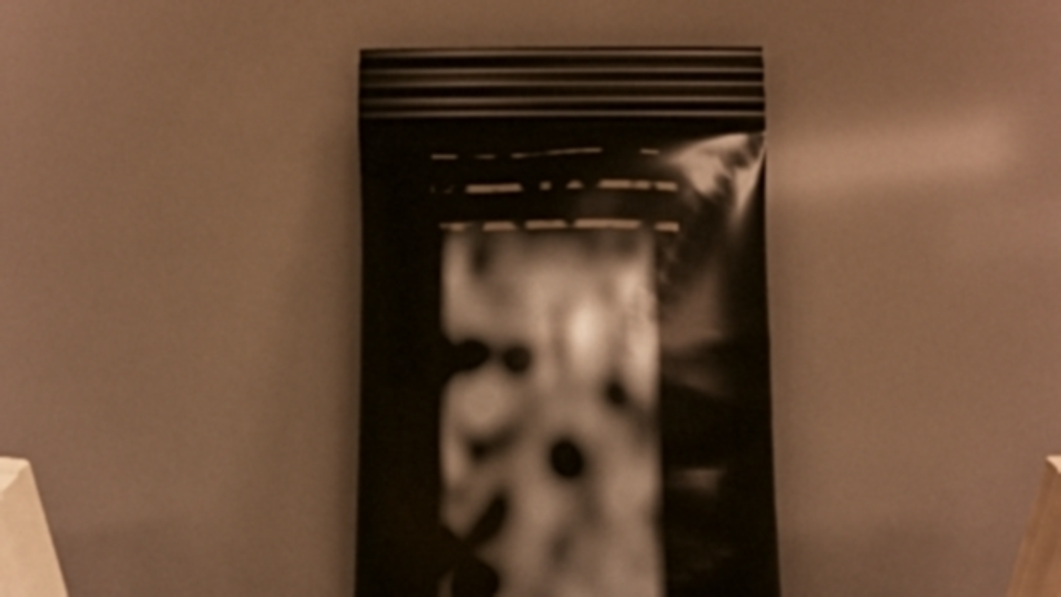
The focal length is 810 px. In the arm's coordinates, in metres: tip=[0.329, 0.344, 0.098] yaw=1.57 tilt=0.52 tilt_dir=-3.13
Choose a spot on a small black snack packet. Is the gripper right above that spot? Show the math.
Small black snack packet: at (614, 198)
Spot straight below the gripper: (536, 456)
Gap right in the image ≈ 0.012 m
Gap up in the image ≈ 0.038 m
Image right, in the arm's axes = (cos(yaw), sin(yaw)) = (cos(1.57), sin(1.57)) = (0.001, 1.000)
Image up, in the arm's axes = (-sin(yaw), cos(yaw)) = (-1.000, 0.001)
Move = gap right × image right + gap up × image up = 0.012 × (0.001, 1.000) + 0.038 × (-1.000, 0.001) = (-0.038, 0.012) m
Target = tip + move = (0.329, 0.344) + (-0.038, 0.012) = (0.291, 0.356) m
Distance to move = √((-0.038)² + 0.012²) = 0.040 m
Lined up (within 0.02 m)? 0.040 ≥ 0.02, so no
